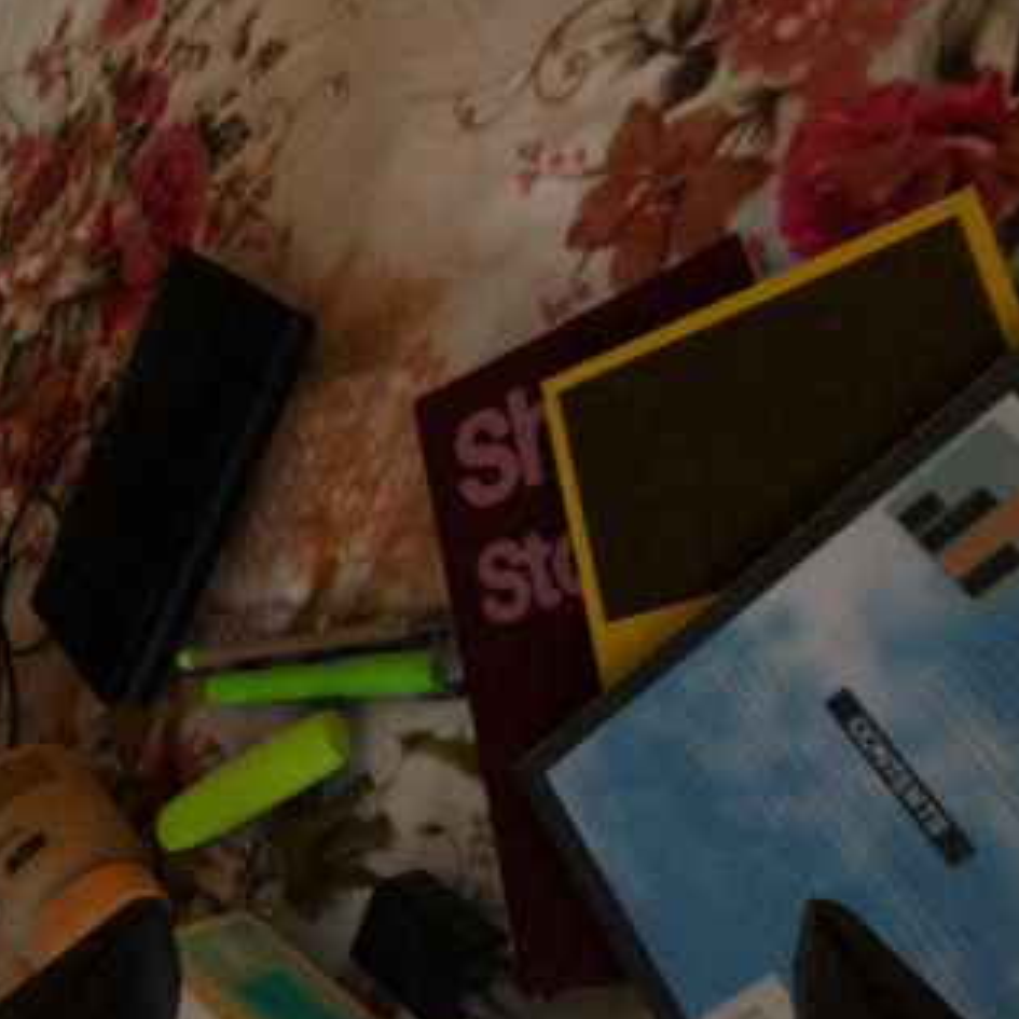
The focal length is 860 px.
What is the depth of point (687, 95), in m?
0.28
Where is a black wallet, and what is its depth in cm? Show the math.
Position in the image: (182, 386)
Opposite edges: (81, 673), (249, 281)
Apparent size = √((249 − 81)² + (673 − 281)²) = 426 px
True size ≈ 18.8 cm
Depth = focal length × true size ÷ apparent size = 860 × 18.8 ÷ 426 = 38.0 cm
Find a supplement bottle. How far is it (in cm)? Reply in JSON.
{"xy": [27, 800], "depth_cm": 35.4}
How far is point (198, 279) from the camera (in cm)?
37.3
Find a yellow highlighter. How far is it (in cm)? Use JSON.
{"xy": [192, 826], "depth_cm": 33.8}
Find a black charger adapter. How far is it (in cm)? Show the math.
Position in the image: (405, 933)
Opposite edges: (367, 906), (517, 1018)
Apparent size = √((517 − 367)² + (1018 − 906)²) = 187 px
True size ≈ 5.8 cm
Depth = focal length × true size ÷ apparent size = 860 × 5.8 ÷ 187 = 26.7 cm
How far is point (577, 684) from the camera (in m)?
0.24
